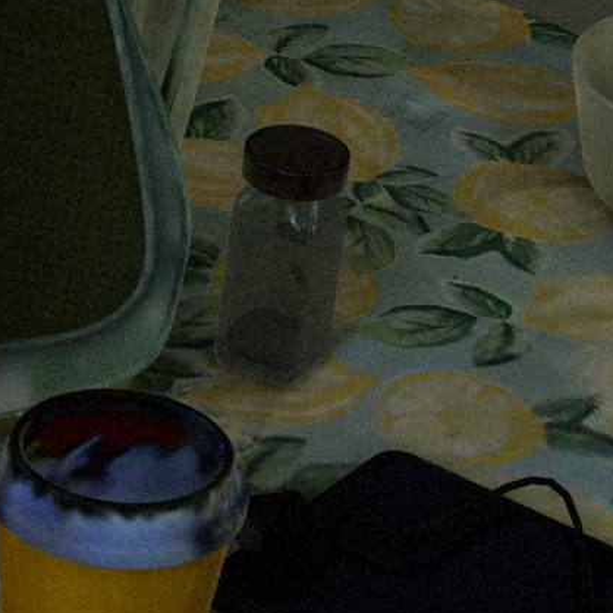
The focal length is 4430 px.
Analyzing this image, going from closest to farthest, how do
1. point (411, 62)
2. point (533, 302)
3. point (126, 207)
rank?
point (126, 207) → point (533, 302) → point (411, 62)

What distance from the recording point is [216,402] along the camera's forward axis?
1.913m

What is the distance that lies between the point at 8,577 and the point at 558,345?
17.03 inches

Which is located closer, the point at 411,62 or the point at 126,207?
the point at 126,207

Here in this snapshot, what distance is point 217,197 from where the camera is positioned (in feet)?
6.814

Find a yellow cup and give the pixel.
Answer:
[93,596]

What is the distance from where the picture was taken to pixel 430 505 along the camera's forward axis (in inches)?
72.50

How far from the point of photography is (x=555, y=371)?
1971 millimetres

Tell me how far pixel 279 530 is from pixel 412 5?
0.560 metres

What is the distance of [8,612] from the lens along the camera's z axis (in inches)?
64.52

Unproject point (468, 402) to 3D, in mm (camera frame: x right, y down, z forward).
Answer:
(71, 42, 1939)

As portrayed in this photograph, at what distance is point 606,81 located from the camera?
214.3 cm

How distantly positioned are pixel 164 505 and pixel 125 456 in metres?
0.040

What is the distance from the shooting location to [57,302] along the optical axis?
1818 millimetres

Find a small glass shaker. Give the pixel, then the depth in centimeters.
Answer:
[286,279], 190.4 centimeters

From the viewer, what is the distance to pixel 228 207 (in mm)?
2069

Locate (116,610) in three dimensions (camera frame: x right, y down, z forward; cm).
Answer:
(-6.9, 11.1, 161.2)

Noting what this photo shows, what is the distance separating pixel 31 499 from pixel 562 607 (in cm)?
27.6
